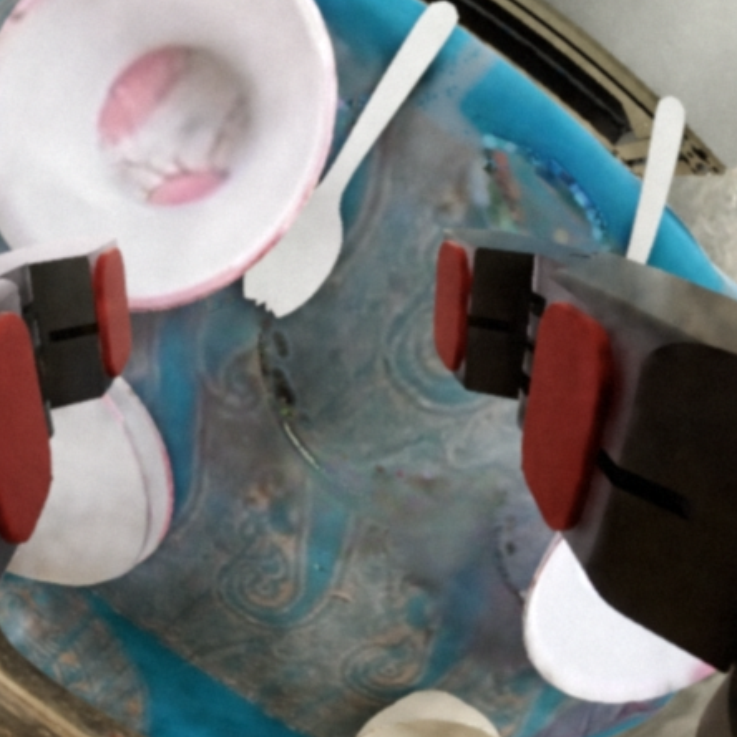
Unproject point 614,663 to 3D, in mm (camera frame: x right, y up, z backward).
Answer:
(142, -161, -254)

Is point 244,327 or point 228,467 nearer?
point 244,327

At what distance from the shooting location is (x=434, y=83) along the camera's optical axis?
0.21 meters

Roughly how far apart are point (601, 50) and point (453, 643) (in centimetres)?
36.1

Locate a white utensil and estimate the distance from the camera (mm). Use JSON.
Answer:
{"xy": [659, 145], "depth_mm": 207}

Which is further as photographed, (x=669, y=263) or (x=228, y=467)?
(x=228, y=467)

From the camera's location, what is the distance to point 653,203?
210 millimetres

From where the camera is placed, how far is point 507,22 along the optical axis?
37.8cm

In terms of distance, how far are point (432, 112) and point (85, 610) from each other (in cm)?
36.7

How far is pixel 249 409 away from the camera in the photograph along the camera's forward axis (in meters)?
0.26

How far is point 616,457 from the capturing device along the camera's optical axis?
0.223 feet

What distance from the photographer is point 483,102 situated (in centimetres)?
20.7

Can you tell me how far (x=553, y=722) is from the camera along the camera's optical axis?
0.31 metres

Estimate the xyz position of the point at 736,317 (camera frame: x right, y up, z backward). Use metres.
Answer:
(0.056, 0.007, -0.069)

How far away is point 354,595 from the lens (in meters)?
0.29

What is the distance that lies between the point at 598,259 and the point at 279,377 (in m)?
0.17

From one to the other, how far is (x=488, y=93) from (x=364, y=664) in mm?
318

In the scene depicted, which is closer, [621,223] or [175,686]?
[621,223]
